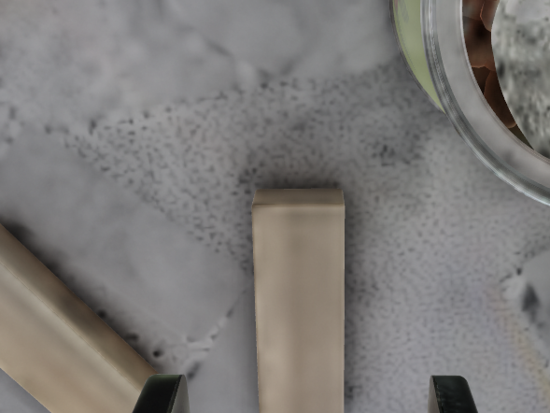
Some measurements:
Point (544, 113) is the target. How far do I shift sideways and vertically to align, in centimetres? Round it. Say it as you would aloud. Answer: Right five centimetres, up five centimetres.
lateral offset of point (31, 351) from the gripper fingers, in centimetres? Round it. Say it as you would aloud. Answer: Left eight centimetres.
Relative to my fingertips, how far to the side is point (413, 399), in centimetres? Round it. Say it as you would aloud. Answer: Right three centimetres.
